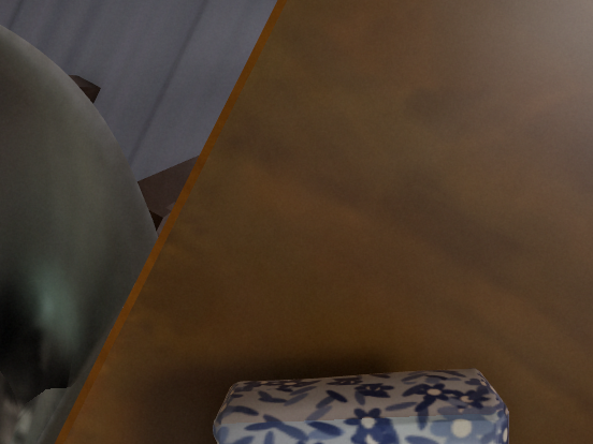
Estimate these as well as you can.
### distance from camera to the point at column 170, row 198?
0.542 m.

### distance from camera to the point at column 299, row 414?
0.123 m.

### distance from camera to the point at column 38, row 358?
0.186 m.

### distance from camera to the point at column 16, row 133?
0.239 m.

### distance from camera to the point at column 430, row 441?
0.120 m.

